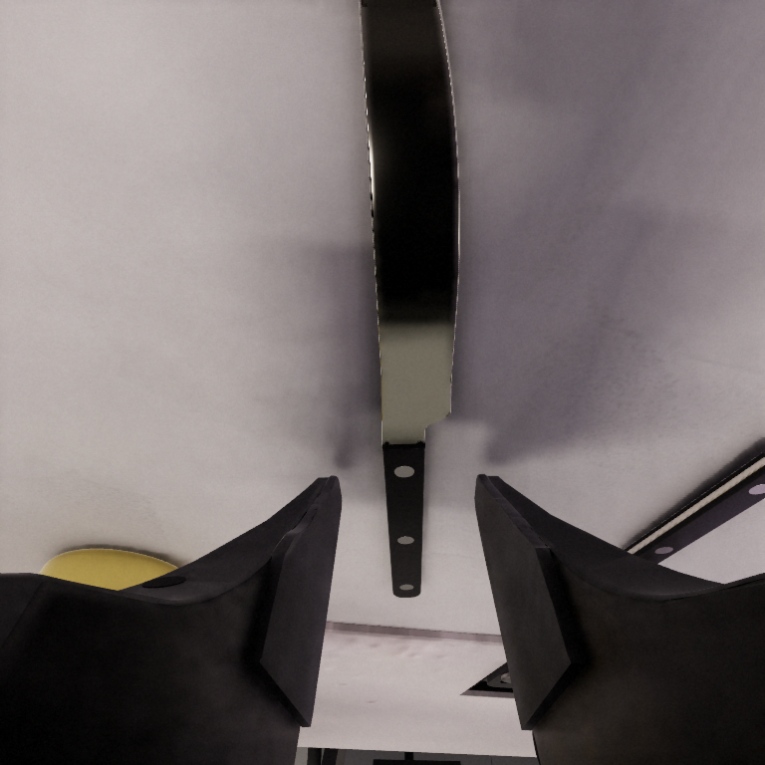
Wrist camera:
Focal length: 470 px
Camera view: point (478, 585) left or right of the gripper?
right
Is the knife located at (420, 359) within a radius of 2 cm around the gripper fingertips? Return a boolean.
false
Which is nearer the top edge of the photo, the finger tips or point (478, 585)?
the finger tips
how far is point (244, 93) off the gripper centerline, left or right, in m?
left by 0.031 m
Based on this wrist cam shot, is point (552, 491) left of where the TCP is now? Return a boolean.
false
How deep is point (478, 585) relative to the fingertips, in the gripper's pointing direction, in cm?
1.2 cm
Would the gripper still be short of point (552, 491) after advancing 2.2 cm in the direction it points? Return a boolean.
false
